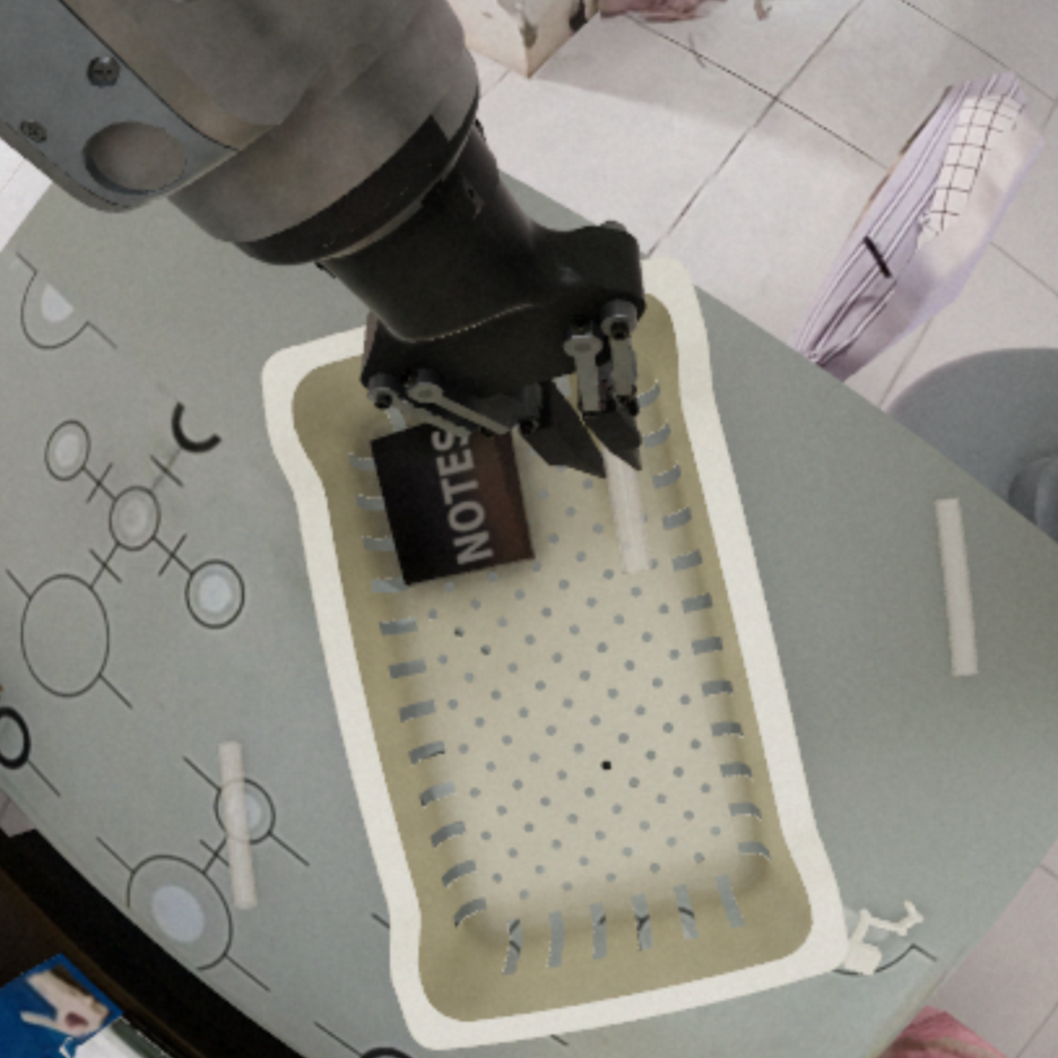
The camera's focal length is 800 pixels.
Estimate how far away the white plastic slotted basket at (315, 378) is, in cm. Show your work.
Actual size ≈ 18.5 cm
Edge pixels: (336, 712), (766, 610)
Apparent size = √((766 − 336)² + (712 − 610)²) = 442 px
Distance from the camera = focal length × actual size ÷ apparent size = 800 × 18.5 ÷ 442 = 33.5 cm
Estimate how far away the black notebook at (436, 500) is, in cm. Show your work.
Actual size ≈ 6.7 cm
Edge pixels: (387, 511), (522, 482)
Apparent size = √((522 − 387)² + (511 − 482)²) = 138 px
Distance from the camera = focal length × actual size ÷ apparent size = 800 × 6.7 ÷ 138 = 38.8 cm
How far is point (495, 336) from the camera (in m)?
0.221
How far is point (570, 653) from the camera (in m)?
0.377
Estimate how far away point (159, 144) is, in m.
0.093
